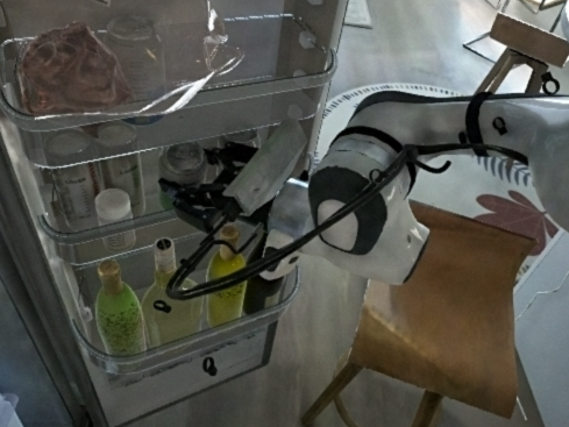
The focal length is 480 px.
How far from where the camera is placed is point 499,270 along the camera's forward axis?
115.3 centimetres

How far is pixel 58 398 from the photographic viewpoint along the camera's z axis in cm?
112.2

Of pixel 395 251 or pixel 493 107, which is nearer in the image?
pixel 493 107

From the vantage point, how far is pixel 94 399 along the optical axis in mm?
1099

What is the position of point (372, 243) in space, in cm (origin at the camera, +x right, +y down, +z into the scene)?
(9.2, 3.1, 49.1)

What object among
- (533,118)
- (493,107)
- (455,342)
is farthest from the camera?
(455,342)

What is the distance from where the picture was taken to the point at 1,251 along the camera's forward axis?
0.781m

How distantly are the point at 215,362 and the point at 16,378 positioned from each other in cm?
44.6

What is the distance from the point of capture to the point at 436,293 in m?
1.107

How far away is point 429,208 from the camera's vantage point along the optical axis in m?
1.119

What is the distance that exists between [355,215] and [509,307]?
32.18 inches

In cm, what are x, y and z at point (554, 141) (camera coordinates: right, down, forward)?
(19.7, -5.3, 34.1)

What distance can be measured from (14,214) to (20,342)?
1.322 ft

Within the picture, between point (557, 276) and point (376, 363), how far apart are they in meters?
0.888

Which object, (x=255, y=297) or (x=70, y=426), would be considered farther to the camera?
(x=70, y=426)

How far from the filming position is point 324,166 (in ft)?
1.532

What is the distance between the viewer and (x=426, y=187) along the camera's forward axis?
2265mm
